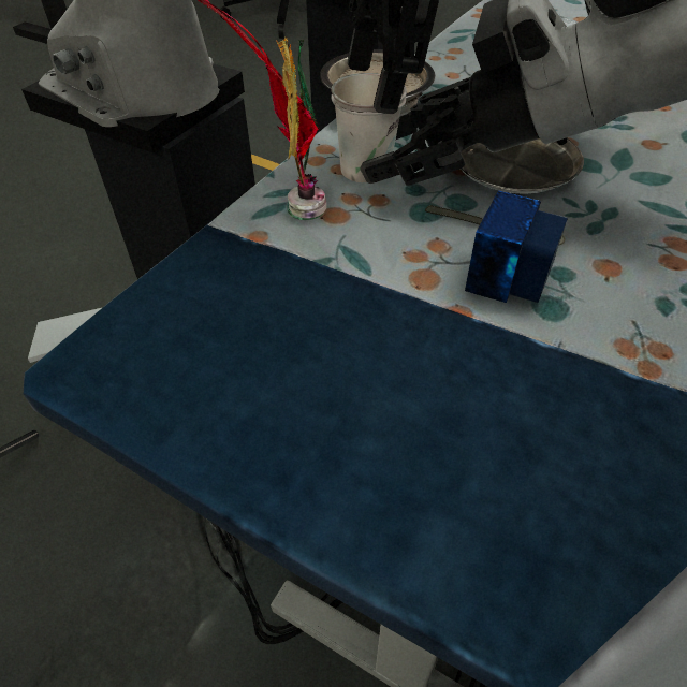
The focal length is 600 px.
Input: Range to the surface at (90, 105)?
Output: The surface at (90, 105) sits 684 millimeters from the camera.
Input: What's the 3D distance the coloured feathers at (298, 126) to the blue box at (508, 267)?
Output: In the real scene, the coloured feathers at (298, 126) and the blue box at (508, 267) are separated by 220 millimeters, point to point.
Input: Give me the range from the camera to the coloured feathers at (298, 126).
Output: Seen from the camera, the coloured feathers at (298, 126) lies at a depth of 523 millimeters.
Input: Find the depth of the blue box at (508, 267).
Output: The depth of the blue box at (508, 267) is 474 millimeters.
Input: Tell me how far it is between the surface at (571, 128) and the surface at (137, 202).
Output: Measured in 3D, the distance from the surface at (571, 128) to the surface at (137, 202) is 533 millimeters.
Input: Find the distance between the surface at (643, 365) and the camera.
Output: From the lens, the surface at (643, 365) is about 452 millimeters away.
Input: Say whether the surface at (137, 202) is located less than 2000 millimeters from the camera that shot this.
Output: yes
